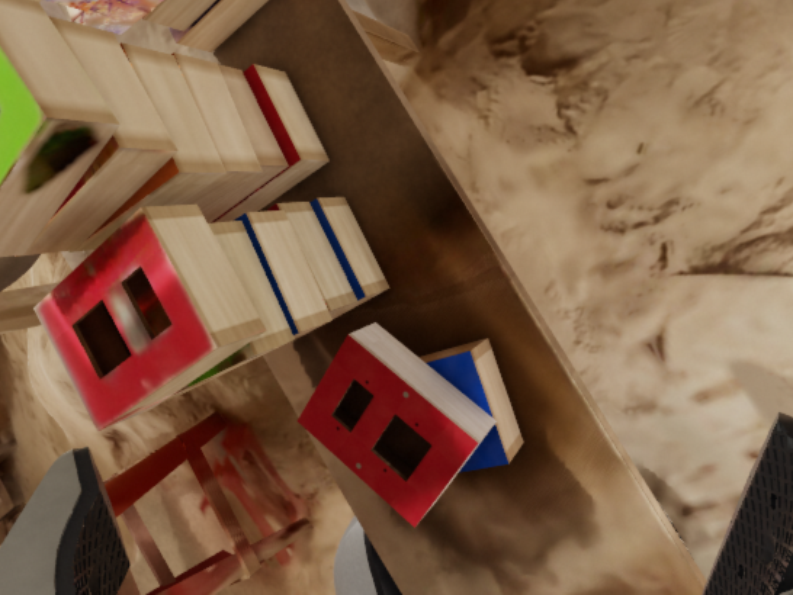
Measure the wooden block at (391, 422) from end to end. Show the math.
True size ≈ 11.2 cm
Opposite edges: (326, 369), (455, 474)
Size in the image = √((455 - 326)² + (474 - 369)²) = 166 px
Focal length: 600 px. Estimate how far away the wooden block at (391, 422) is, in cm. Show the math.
Depth = focal length · true size / size in the image = 600 · 11.2 / 166 = 40.5 cm
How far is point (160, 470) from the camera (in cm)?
130.0
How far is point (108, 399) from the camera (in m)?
0.34
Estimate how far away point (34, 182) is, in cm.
29.7
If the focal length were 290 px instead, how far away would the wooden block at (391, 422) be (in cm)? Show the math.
Depth = focal length · true size / size in the image = 290 · 11.2 / 166 = 19.6 cm
